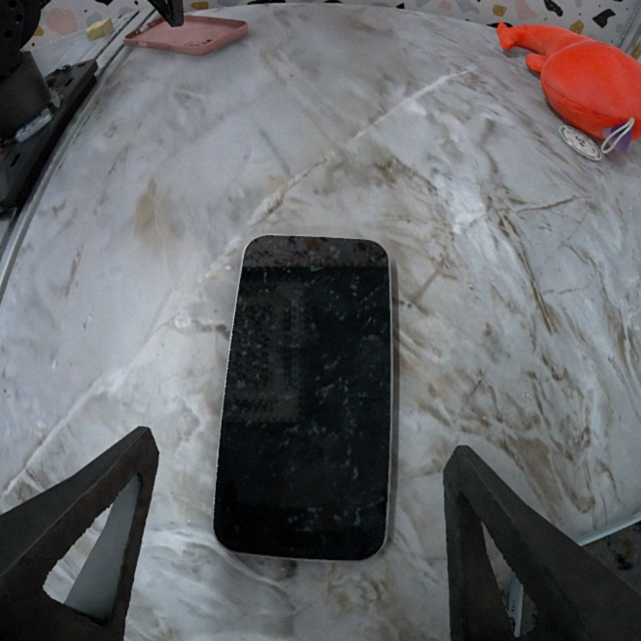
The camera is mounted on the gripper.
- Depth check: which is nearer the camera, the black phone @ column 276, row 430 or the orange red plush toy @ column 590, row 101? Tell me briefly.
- the black phone
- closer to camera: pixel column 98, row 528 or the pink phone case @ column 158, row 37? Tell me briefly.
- Pixel column 98, row 528 is closer to the camera.
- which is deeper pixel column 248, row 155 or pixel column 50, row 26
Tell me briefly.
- Pixel column 50, row 26 is further.
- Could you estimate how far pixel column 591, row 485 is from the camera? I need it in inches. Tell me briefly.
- Roughly 5.5 inches.
